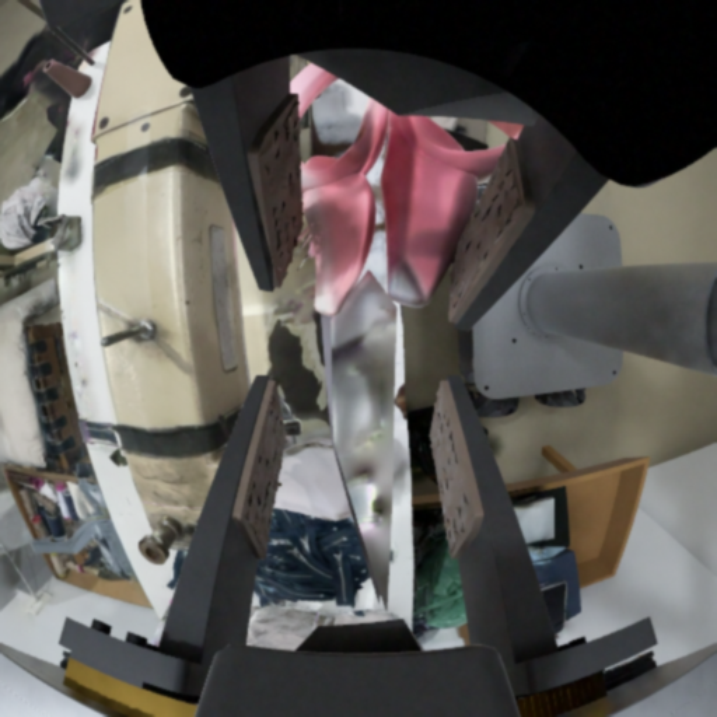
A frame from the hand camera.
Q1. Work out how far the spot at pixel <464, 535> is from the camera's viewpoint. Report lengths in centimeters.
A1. 7 cm.

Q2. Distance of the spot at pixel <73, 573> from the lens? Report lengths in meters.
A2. Roughly 0.79 m from the viewpoint.

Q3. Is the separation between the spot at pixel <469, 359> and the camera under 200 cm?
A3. Yes.

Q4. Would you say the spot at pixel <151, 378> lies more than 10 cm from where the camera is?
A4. Yes.

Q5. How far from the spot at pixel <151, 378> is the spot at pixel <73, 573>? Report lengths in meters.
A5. Approximately 1.30 m.

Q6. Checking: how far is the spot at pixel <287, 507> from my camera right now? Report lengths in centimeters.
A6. Looks like 38 cm.

